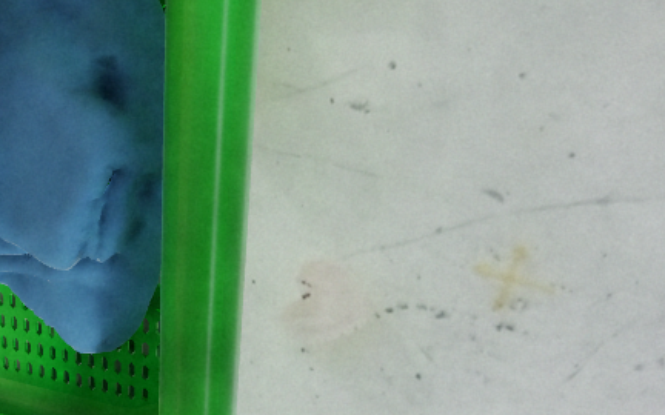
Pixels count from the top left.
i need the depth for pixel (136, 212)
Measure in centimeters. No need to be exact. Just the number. 15
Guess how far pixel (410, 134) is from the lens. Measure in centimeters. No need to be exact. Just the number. 19
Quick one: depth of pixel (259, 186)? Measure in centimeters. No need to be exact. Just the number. 19
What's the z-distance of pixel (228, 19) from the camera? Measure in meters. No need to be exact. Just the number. 0.08
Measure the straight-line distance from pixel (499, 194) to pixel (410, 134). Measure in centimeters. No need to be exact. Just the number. 4
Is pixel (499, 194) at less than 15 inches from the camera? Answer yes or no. yes
